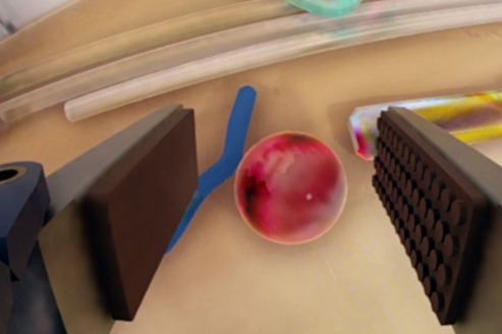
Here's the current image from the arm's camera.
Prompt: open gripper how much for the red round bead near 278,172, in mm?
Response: 27

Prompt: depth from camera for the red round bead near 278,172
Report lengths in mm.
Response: 93

